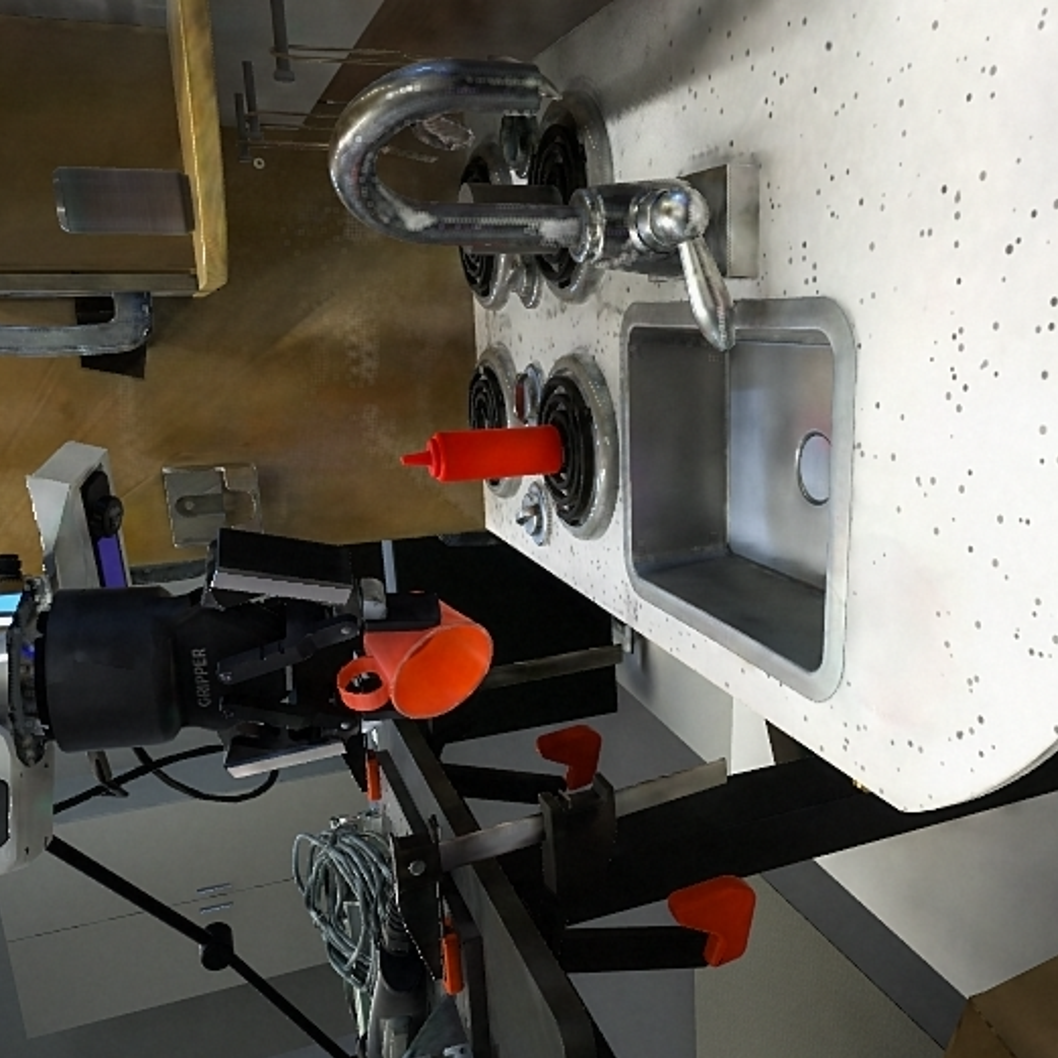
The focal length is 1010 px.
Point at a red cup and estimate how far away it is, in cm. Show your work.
Location: (437, 652)
Endpoints: (343, 701), (490, 635)
Size in the image = sqrt((490 - 343)**2 + (701 - 635)**2) = 161 px
Real size ~ 7.8 cm
Distance = focal length * real size / size in the image = 1010 * 7.8 / 161 = 48.9 cm
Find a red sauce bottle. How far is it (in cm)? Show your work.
Location: (492, 461)
Endpoints: (402, 460), (562, 447)
Size in the image = sqrt((562 - 402)**2 + (460 - 447)**2) = 161 px
Real size ~ 11.1 cm
Distance = focal length * real size / size in the image = 1010 * 11.1 / 161 = 69.6 cm
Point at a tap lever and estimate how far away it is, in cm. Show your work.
Location: (681, 206)
Endpoints: (666, 191), (703, 335)
Size in the image = sqrt((703 - 666)**2 + (335 - 191)**2) = 149 px
Real size ~ 6.6 cm
Distance = focal length * real size / size in the image = 1010 * 6.6 / 149 = 44.7 cm
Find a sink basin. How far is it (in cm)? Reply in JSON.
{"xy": [752, 409], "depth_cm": 63.4}
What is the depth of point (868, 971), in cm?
148.5
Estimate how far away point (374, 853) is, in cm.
76.9
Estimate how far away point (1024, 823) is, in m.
1.152
